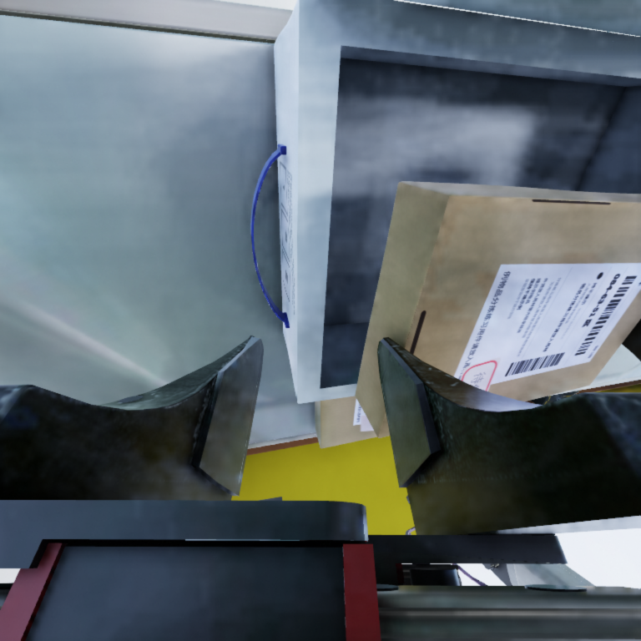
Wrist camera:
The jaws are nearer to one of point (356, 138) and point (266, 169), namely point (266, 169).
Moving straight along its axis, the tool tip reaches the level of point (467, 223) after 12 millimetres.
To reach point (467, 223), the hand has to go right.
